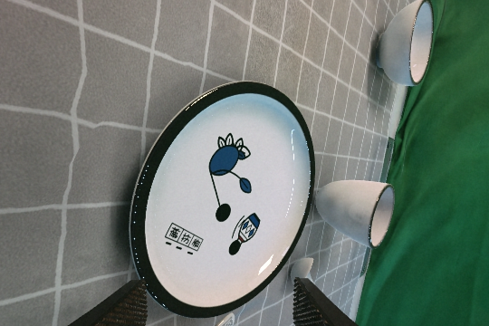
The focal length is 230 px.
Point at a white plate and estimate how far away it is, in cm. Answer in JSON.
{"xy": [241, 196], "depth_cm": 20.4}
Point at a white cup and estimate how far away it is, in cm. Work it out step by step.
Position in the image: (341, 205)
Edge pixels: (316, 207), (391, 217)
Span in the image = sqrt((391 - 316)**2 + (217 - 207)**2) = 76 px
Physical span ~ 9.1 cm
Distance from the camera = focal length * physical span / span in the image = 230 * 9.1 / 76 = 27.5 cm
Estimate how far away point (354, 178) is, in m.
0.381
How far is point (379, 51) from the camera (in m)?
0.346
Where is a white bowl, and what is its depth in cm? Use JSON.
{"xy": [402, 48], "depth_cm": 30.4}
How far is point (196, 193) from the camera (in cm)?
17.2
